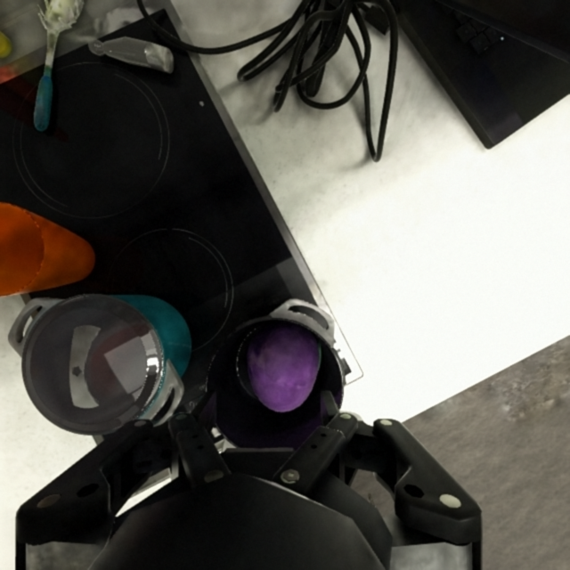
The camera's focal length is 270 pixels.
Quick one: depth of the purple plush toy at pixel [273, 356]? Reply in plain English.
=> As far as I can tell, the purple plush toy at pixel [273, 356] is 23.8cm from the camera.
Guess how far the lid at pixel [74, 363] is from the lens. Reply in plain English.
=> The camera is separated from the lid at pixel [74, 363] by 19.7cm.
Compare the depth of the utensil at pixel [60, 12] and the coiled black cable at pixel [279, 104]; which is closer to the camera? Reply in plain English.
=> Of the utensil at pixel [60, 12] and the coiled black cable at pixel [279, 104], the camera is closer to the coiled black cable.
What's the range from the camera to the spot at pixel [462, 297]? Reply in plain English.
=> From the lens, the spot at pixel [462, 297] is about 30.4cm away.
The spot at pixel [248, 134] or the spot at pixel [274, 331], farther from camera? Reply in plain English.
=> Of the spot at pixel [248, 134] and the spot at pixel [274, 331], the one with the larger depth is the spot at pixel [248, 134].
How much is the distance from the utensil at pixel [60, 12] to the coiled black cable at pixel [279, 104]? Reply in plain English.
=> The real-world distance between the utensil at pixel [60, 12] and the coiled black cable at pixel [279, 104] is approximately 28.6cm.
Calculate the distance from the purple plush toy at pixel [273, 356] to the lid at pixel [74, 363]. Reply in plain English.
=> Measured in 3D, the distance from the purple plush toy at pixel [273, 356] to the lid at pixel [74, 363] is 15.1cm.
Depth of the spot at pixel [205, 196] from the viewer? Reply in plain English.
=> As far as I can tell, the spot at pixel [205, 196] is 30.0cm from the camera.
